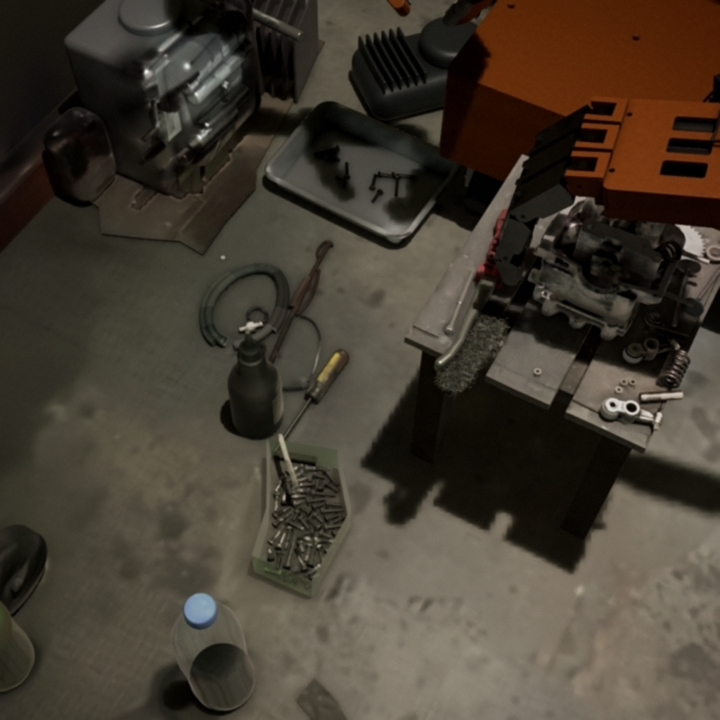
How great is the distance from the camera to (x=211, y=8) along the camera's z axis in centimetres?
145.1

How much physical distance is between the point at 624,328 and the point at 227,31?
0.76 meters

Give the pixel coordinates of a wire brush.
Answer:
(476, 352)

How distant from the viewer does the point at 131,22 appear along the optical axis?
140.4 cm

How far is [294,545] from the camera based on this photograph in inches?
49.92

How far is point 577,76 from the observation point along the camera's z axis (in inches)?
51.57

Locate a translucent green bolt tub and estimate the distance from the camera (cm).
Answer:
(287,454), 127.2 cm

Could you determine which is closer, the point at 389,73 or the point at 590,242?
the point at 590,242

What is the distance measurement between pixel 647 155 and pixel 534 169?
10.8 cm

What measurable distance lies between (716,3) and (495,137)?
0.37 m

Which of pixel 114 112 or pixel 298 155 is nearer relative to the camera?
pixel 114 112

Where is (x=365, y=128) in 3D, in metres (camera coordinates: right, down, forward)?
(0.010, -0.384, 1.653)

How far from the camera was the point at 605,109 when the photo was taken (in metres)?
0.90

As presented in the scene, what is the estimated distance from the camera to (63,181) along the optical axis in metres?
1.53

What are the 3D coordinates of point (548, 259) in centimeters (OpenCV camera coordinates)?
(19.5, -10.5, 103.3)

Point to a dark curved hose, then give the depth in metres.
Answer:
(276, 322), 1.452 metres

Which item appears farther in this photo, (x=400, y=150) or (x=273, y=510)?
(x=400, y=150)

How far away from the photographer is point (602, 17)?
1.38 metres

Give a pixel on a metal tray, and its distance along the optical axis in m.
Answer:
(412,202), 1.591 m

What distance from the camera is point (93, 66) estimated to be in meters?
1.41

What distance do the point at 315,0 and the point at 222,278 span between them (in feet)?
1.73

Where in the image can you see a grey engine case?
(193, 93)
